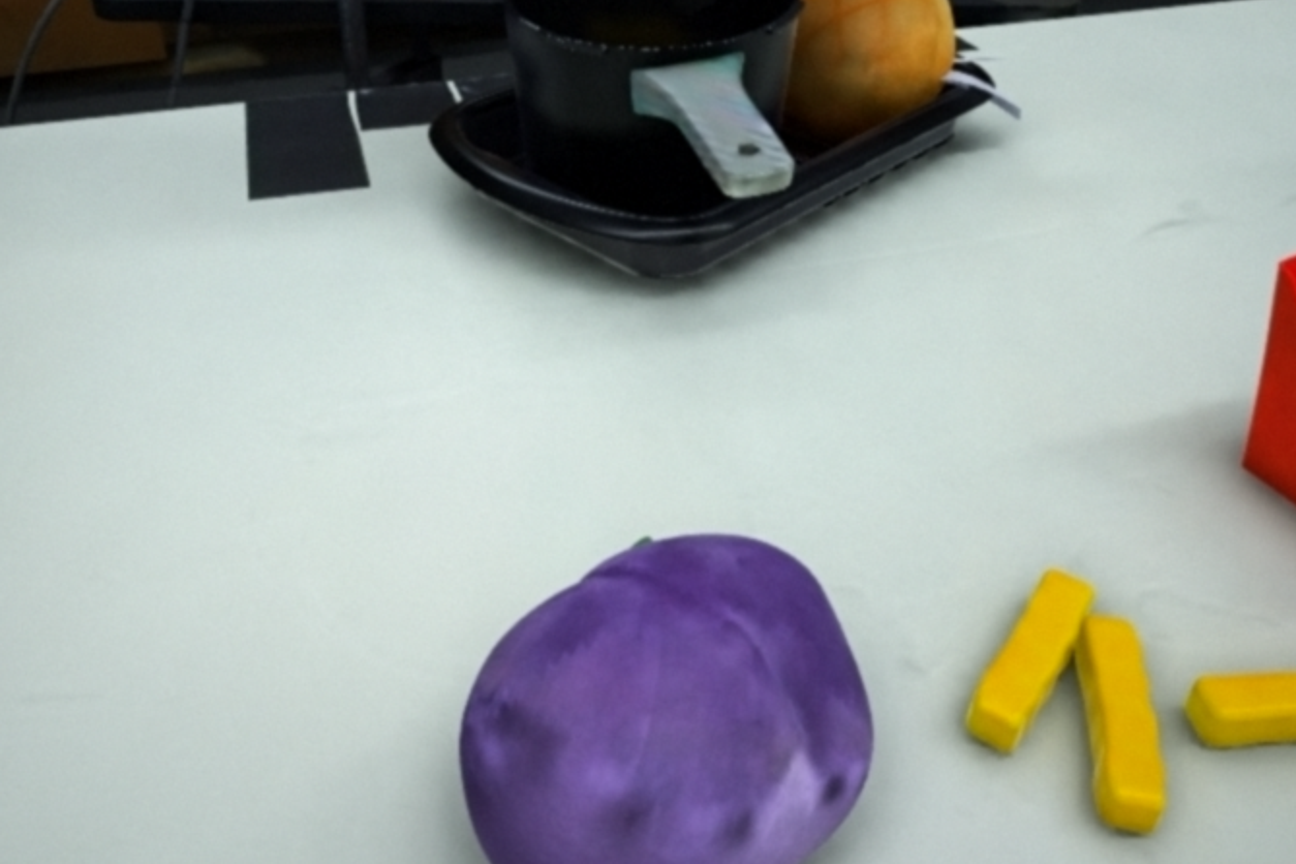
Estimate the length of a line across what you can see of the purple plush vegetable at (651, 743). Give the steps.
Actual span: about 7.9 cm
Endpoints: (480, 845), (843, 631)
Span in the image = sqrt((843 - 480)^2 + (845 - 631)^2) = 421 px
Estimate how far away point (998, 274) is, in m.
0.435
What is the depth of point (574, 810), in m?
0.193
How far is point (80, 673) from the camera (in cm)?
27.5
